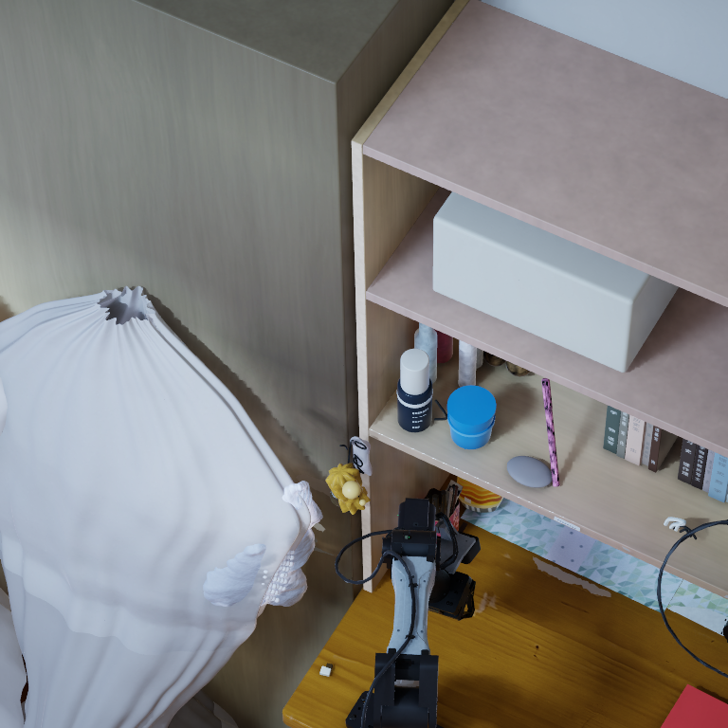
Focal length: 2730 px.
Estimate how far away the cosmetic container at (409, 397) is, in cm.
397.8
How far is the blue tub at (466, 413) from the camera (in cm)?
403.2
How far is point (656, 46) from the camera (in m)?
3.592
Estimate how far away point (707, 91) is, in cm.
360.2
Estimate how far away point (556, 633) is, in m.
4.410
